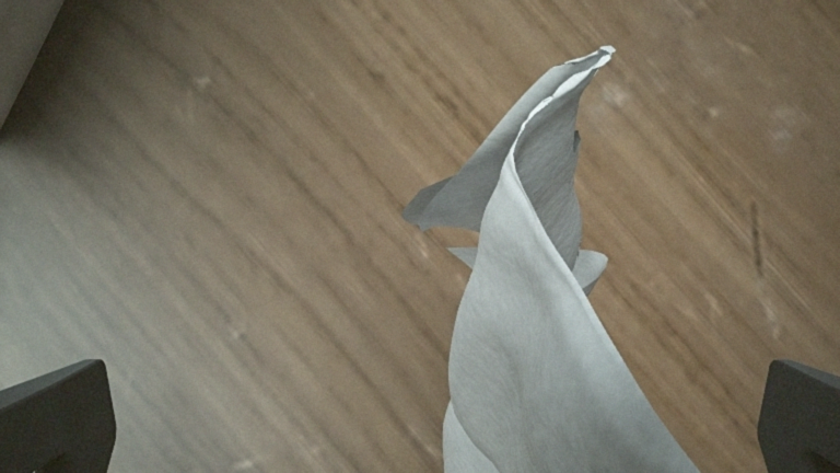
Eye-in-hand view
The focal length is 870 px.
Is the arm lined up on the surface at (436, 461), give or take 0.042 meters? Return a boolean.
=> false
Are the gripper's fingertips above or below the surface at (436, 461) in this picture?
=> above
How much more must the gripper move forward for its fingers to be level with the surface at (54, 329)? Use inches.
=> 2.3
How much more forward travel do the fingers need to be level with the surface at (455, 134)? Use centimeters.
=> 10.9
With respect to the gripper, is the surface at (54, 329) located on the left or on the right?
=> left
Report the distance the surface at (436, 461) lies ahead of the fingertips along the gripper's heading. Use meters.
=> 0.057
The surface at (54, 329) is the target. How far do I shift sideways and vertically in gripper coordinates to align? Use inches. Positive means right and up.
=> (-3.4, -0.9)
